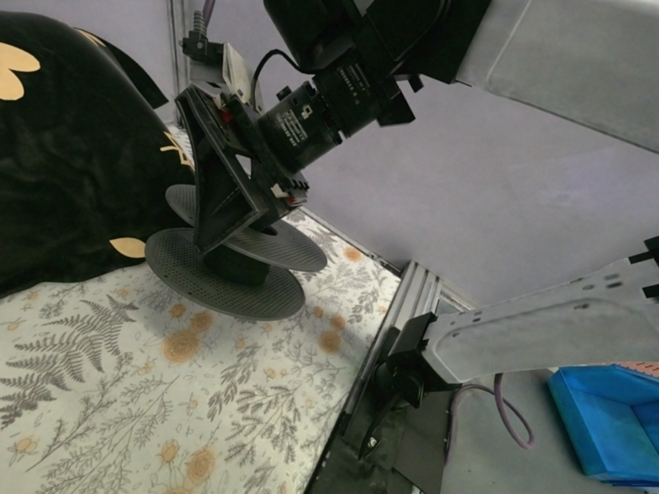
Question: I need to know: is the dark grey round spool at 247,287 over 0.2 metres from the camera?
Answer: Yes

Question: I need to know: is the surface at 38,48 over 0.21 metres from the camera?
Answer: Yes

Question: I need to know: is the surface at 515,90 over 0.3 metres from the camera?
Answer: No

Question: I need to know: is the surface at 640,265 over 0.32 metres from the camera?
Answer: No

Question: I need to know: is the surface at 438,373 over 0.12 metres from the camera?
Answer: Yes

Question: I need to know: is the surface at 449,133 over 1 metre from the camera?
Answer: No

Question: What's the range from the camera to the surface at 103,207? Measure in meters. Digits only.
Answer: 0.354

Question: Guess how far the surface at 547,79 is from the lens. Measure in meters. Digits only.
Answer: 0.139

